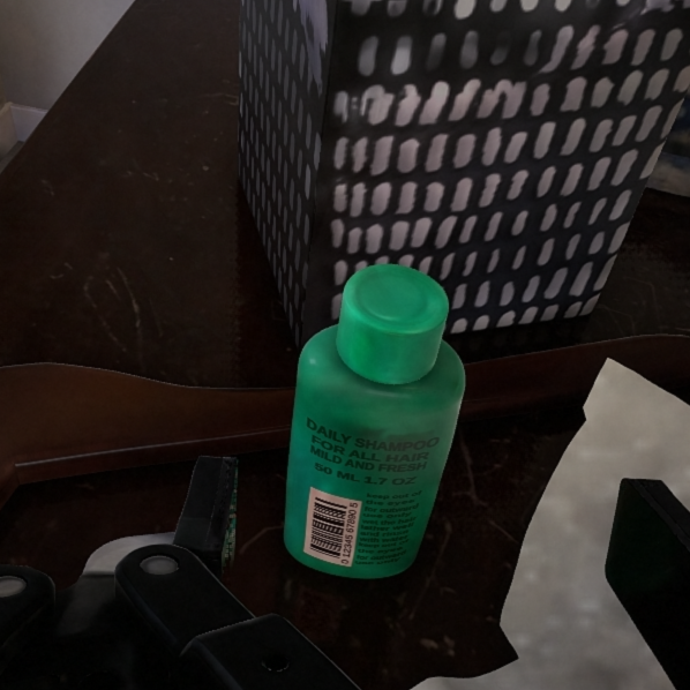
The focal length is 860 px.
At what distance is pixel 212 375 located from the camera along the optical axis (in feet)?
0.955

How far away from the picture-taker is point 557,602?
237mm

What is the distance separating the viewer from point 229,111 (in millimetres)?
410

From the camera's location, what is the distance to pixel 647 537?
0.488ft

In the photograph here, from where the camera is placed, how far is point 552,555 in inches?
9.48

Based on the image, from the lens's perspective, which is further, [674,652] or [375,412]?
[375,412]

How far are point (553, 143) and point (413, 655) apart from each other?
15.5cm

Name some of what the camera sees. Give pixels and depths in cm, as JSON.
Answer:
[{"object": "green bottle", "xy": [364, 435], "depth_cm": 19.5}]

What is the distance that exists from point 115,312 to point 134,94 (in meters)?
0.152

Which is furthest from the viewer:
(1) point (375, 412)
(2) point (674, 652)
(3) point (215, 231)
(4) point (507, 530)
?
(3) point (215, 231)

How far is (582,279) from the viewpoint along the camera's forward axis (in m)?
0.313

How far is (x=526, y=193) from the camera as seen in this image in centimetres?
27.4

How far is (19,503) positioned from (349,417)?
116 mm

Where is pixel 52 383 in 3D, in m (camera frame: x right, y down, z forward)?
(-0.091, 0.012, 0.266)

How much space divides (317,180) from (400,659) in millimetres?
135

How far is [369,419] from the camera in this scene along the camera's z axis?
19.0cm

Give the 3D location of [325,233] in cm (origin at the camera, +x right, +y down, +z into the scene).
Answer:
(-0.6, -3.4, 26.3)

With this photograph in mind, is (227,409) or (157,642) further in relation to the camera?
(227,409)
